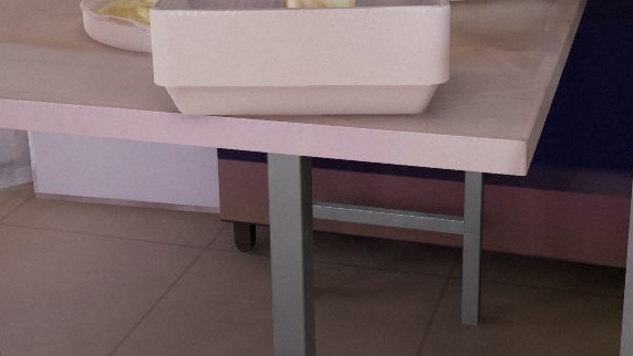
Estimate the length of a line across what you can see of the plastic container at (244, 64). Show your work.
True size: about 20.6 cm
Edge pixels: (151, 45), (449, 41)
Apparent size = sqrt((449 - 151)^2 + (45 - 41)^2) = 298 px
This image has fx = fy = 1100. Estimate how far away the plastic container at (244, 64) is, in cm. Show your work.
Distance = focal length * true size / apparent size = 1100 * 20.6 / 298 = 76.0 cm
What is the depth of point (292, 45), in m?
0.762
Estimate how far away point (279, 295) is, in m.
1.097
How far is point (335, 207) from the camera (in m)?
2.363
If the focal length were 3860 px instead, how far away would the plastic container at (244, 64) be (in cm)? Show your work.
Distance = focal length * true size / apparent size = 3860 * 20.6 / 298 = 266.8 cm
